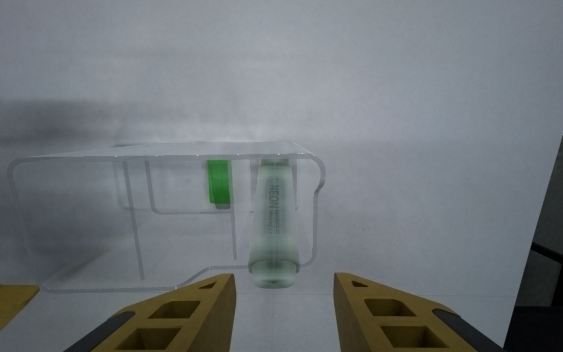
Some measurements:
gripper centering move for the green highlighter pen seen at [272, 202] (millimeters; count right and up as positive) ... (-8, +10)
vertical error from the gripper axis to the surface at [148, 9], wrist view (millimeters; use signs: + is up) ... +129
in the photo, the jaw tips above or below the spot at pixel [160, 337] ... above
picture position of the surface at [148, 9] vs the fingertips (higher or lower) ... higher
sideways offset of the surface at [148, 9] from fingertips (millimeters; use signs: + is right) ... -103
